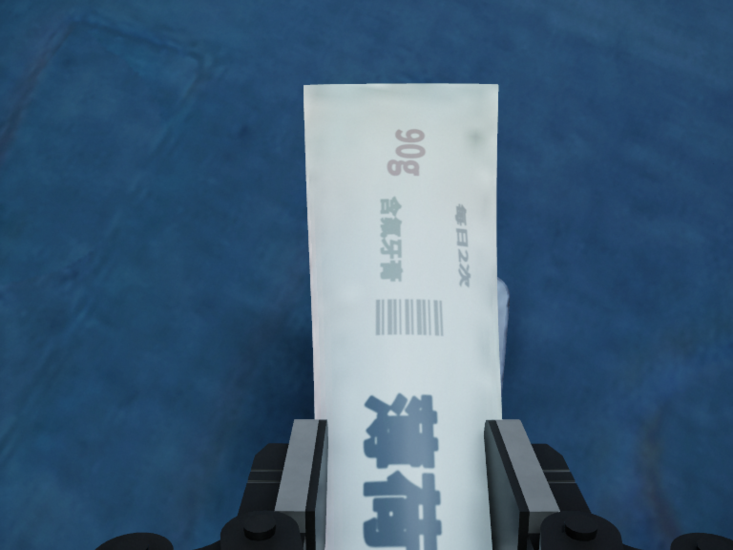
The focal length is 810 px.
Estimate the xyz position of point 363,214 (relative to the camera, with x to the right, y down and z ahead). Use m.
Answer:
(-0.001, -0.015, 0.195)

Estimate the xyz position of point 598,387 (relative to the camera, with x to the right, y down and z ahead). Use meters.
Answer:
(0.083, 0.040, 0.289)

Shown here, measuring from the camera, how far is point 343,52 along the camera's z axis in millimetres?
333

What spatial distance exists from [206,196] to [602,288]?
154 mm

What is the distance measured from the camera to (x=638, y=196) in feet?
1.037

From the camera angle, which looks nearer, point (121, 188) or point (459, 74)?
point (121, 188)

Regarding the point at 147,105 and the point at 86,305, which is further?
the point at 147,105

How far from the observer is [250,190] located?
31.0cm

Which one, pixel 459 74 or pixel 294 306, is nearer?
pixel 294 306

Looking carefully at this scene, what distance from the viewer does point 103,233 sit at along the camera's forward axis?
0.301 m

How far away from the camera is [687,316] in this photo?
0.300m

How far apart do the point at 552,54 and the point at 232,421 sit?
19.8cm

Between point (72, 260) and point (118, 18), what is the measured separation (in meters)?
0.107

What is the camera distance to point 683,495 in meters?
0.277

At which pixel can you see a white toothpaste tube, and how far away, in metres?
[425, 230], 0.192 metres

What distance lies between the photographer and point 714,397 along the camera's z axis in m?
0.290

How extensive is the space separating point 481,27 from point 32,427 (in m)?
0.235

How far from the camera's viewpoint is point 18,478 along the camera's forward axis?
0.270 meters
